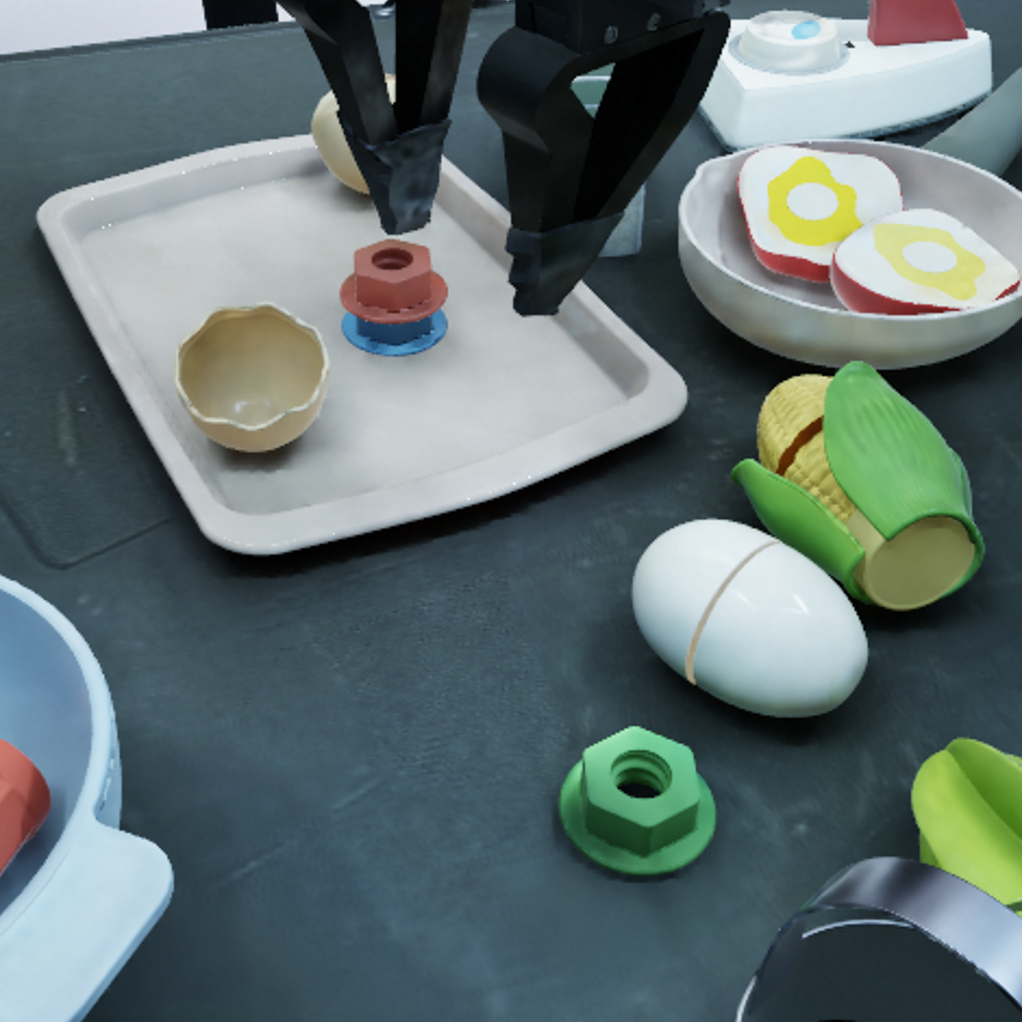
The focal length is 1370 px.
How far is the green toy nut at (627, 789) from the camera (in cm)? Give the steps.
True size ≈ 3.1 cm
Endpoints: (602, 739), (669, 873)
Apparent size = √((669 - 602)² + (873 - 739)²) = 150 px
Distance from the camera = focal length · true size / apparent size = 1370 · 3.1 / 150 = 28.3 cm
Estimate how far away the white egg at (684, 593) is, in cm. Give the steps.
True size ≈ 3.4 cm
Endpoints: (651, 647), (728, 522)
Apparent size = √((728 - 651)² + (647 - 522)²) = 147 px
Distance from the camera = focal length · true size / apparent size = 1370 · 3.4 / 147 = 31.7 cm
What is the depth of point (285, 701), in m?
0.328
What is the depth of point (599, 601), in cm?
35.2
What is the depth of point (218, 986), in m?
0.272
